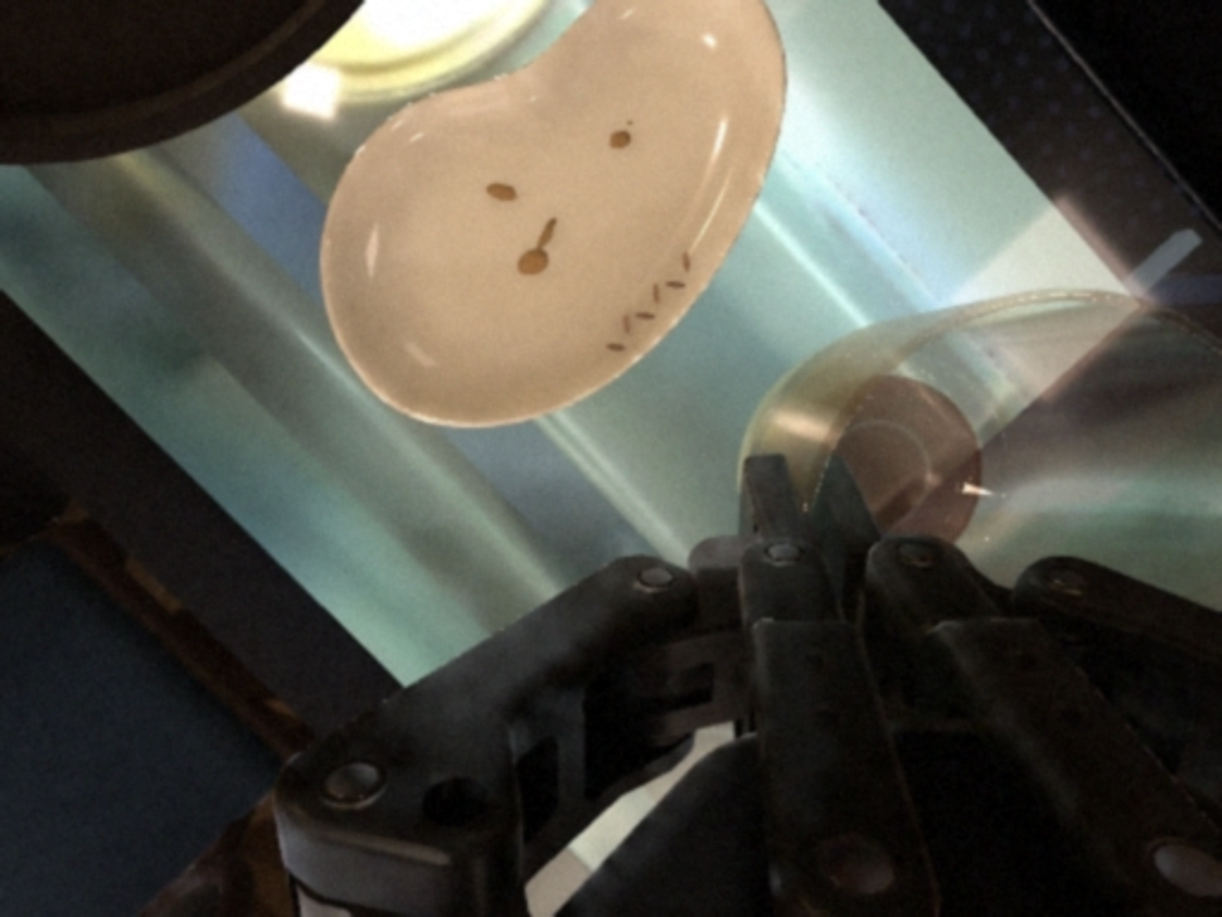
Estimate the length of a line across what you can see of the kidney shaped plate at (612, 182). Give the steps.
Actual size ≈ 18.8 cm
Opposite edges: (336, 340), (787, 89)
Apparent size = √((787 − 336)² + (340 − 89)²) = 516 px
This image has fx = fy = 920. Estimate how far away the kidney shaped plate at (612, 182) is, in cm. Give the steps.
Depth = focal length × actual size / apparent size = 920 × 18.8 / 516 = 33.5 cm
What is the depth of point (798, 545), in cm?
12.6
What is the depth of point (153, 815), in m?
1.188
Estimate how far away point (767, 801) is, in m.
0.080
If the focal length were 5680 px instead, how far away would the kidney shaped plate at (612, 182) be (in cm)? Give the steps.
Depth = focal length × actual size / apparent size = 5680 × 18.8 / 516 = 206.9 cm
